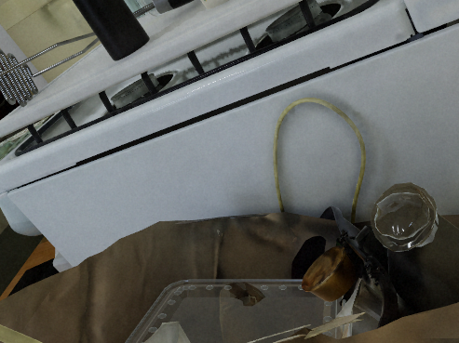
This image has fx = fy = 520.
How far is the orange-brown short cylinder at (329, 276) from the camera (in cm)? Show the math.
Real size ≈ 4.1 cm
Endpoints: (313, 293), (349, 258)
Size in the image = √((349 - 313)² + (293 - 258)²) = 50 px
Distance from the camera = focal length · real size / size in the image = 520 · 4.1 / 50 = 42.6 cm
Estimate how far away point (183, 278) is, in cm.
48.1
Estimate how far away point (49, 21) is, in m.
2.17
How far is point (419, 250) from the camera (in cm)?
32.0
